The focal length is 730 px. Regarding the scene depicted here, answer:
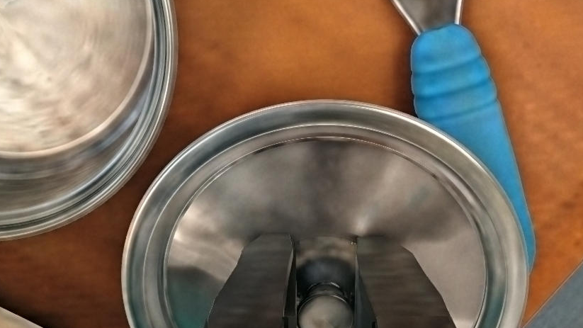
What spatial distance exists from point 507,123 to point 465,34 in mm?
32

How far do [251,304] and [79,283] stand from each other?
0.09m

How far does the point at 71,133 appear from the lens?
19.8 centimetres

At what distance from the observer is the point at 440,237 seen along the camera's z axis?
0.570 ft

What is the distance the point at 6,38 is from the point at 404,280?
0.12 meters

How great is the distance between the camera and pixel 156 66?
0.541 feet

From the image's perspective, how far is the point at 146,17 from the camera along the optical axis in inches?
7.35

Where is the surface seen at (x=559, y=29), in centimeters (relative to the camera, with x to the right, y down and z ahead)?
(6.9, -3.5, 18.7)

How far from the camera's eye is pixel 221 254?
0.18 metres

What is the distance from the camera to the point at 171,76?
162 millimetres

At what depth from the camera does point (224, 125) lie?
16.3 cm

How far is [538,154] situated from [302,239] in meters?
0.07

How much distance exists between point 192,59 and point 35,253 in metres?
0.07

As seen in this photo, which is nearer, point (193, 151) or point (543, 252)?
point (193, 151)

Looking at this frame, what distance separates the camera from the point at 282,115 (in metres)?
0.16

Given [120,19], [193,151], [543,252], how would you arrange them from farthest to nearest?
[543,252], [120,19], [193,151]

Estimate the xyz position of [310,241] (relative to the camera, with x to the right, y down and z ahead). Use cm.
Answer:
(0.4, 1.8, 17.2)

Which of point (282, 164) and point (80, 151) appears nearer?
point (282, 164)

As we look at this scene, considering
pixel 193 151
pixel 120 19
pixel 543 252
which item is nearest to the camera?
pixel 193 151

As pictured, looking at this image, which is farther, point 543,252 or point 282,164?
point 543,252

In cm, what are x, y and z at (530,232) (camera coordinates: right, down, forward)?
(6.3, 1.8, 19.0)

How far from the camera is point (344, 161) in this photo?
0.17 metres

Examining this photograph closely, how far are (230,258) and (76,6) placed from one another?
2.92 inches
